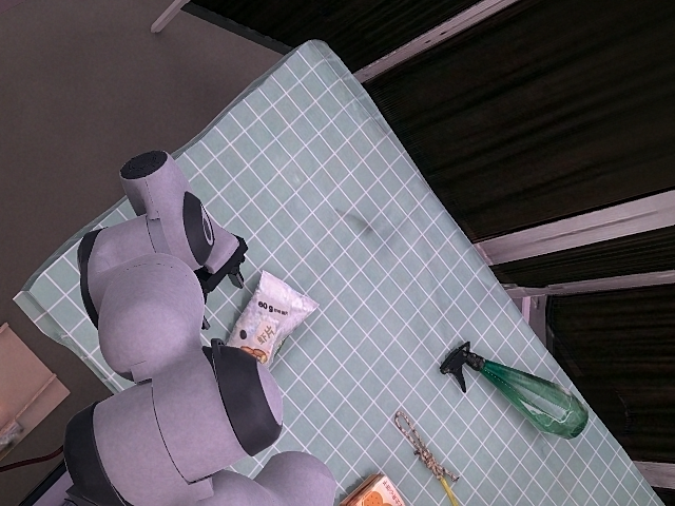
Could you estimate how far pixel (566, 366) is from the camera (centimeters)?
~257 centimetres.
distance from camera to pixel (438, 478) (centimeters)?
~168 centimetres.
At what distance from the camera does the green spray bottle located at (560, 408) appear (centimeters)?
~174 centimetres.
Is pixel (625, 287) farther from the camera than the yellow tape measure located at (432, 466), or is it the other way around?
Pixel (625, 287).
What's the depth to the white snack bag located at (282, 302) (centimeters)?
~152 centimetres.
